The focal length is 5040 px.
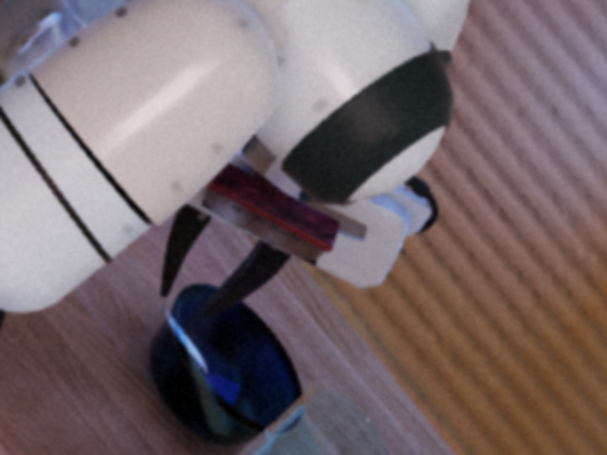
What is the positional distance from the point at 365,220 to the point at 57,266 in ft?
2.194

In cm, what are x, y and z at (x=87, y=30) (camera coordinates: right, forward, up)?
(-11.5, 267.9, 10.5)

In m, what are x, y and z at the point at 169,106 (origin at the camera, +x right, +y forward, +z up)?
(-0.070, 2.646, 0.064)

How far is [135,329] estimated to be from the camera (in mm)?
3451

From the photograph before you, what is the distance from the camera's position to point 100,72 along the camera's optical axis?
2651 millimetres

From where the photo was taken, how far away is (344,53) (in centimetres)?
272.1

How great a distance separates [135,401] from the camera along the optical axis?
3.395 metres

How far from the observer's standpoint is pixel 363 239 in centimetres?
332.3

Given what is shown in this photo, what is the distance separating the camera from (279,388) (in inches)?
137.07

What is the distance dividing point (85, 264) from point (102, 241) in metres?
0.017

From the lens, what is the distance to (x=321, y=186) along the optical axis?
274.0cm

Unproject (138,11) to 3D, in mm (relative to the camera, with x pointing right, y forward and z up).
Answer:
(-88, 2669, 114)

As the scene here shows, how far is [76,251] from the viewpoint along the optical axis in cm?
266.4

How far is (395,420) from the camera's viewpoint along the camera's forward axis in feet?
11.963
